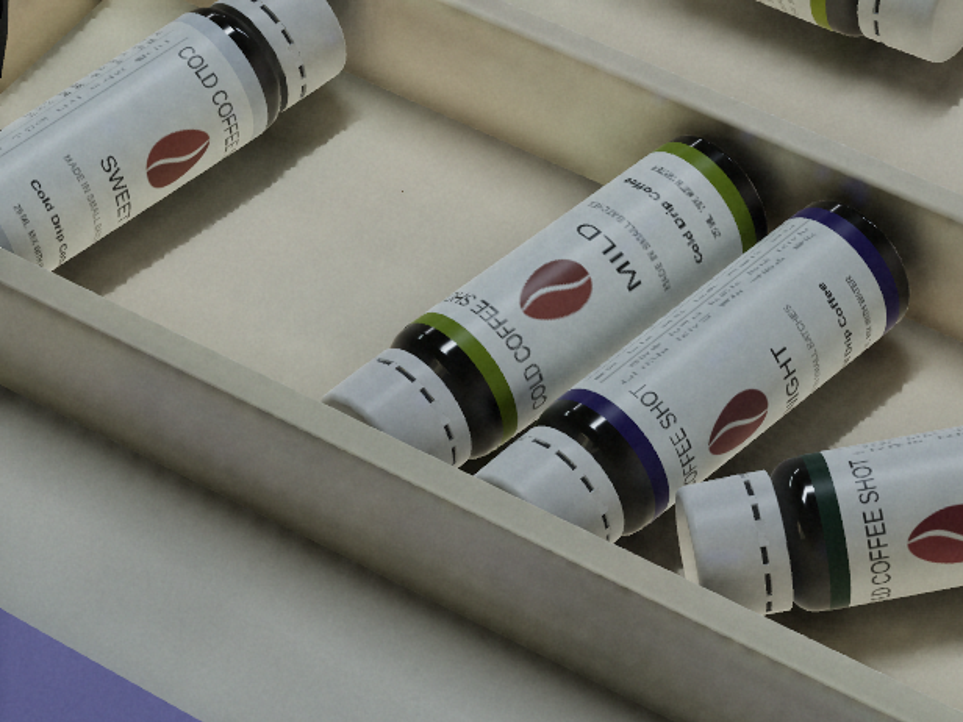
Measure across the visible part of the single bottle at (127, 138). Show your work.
Physical span ≈ 2.4 cm
Opposite edges: (86, 75), (165, 196)
Span in the image = √((165 − 86)² + (196 − 75)²) = 145 px
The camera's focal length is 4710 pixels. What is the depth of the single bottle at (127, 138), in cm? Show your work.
Distance from the camera = focal length × physical span / span in the image = 4710 × 2.4 / 145 = 78.0 cm
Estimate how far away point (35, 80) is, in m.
0.81
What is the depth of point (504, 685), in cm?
70.9
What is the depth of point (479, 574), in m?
0.71
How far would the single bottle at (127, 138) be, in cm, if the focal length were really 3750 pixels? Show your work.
Distance from the camera = focal length × physical span / span in the image = 3750 × 2.4 / 145 = 62.1 cm
